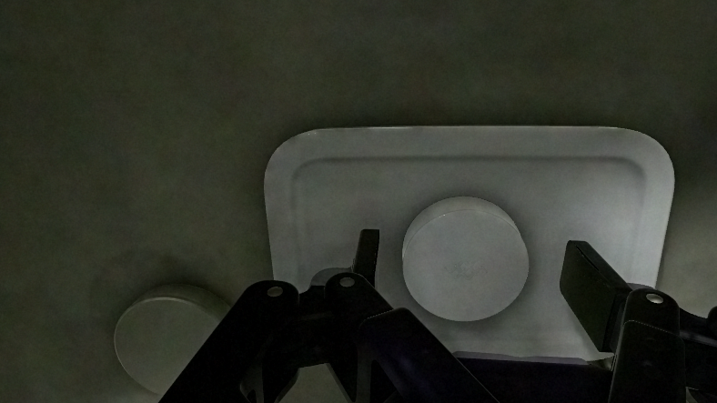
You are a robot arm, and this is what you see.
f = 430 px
(1) Along the hand's own axes, what displacement gets it to the surface at (x=464, y=155)? Round it.
Solution: 0 cm left, then 4 cm up, then 1 cm forward
(2) Tell me whether the surface at (x=56, y=216) is left or right of the end effector.
Solution: left
(3) Ignoring left-right and up-down, how far ahead of the fingers along the tool axis is the surface at (x=56, y=216)? Round it.
Solution: around 4 cm
